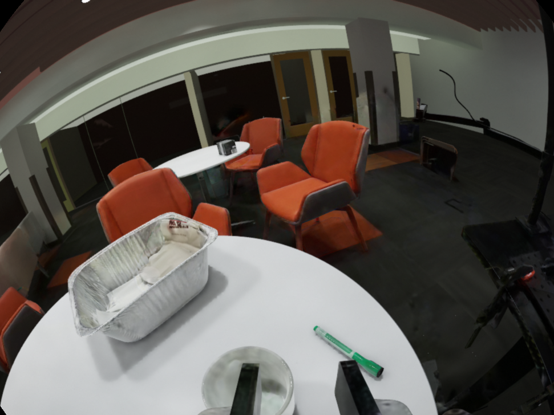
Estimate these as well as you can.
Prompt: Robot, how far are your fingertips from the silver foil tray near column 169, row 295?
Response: 13.6 inches.

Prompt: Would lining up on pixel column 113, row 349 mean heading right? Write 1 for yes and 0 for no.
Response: 0

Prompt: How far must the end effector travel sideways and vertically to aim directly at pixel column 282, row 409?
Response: Left by 0.3 inches; down by 4.0 inches.

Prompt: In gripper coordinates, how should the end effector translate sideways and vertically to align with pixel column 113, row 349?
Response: Left by 12.8 inches; down by 7.4 inches.

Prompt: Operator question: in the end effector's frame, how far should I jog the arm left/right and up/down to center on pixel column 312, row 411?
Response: Right by 1.2 inches; down by 6.8 inches.

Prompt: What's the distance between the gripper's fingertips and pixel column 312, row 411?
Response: 8.3 inches.

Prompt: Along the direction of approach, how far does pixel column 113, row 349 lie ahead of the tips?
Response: 8.5 inches.

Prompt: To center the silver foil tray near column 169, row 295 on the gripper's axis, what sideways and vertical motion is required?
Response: Left by 7.9 inches; down by 3.1 inches.

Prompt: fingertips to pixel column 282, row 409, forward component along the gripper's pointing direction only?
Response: 2.6 inches.

